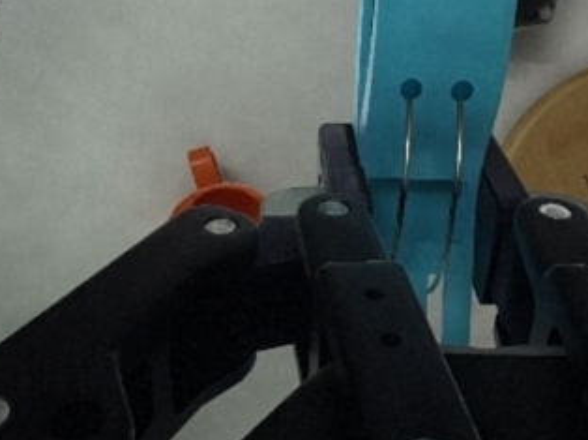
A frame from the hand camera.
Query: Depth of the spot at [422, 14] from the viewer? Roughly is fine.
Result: 5 inches
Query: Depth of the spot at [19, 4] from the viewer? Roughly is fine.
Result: 15 inches
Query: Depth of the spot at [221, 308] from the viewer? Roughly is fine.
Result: 5 inches
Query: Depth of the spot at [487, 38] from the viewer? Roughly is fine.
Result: 5 inches
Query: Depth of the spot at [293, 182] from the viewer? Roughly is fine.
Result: 16 inches
